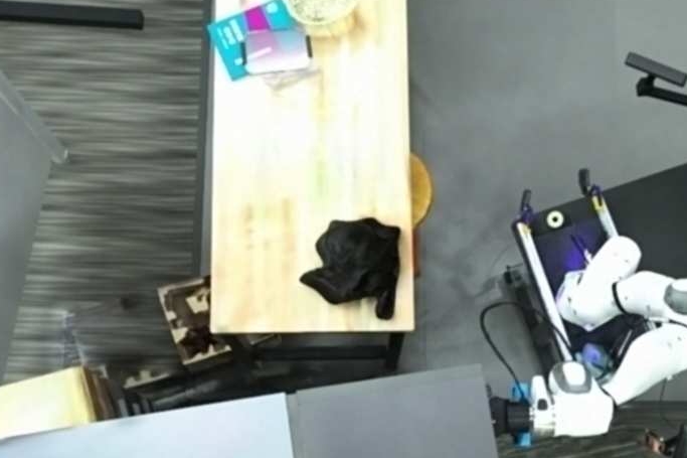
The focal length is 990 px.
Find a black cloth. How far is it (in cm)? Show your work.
Location: (363, 264)
Edges: (316, 249), (399, 275)
Apparent span = √((399 − 316)² + (275 − 249)²) = 87 px
True span ≈ 25.6 cm
Distance = focal length × true span / apparent span = 990 × 25.6 / 87 = 291.3 cm
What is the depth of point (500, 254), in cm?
395.9
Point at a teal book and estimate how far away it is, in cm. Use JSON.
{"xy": [227, 48], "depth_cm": 301.1}
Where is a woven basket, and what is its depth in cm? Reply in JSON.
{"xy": [291, 7], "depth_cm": 302.7}
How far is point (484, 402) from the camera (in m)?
2.00
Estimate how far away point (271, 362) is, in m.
3.81
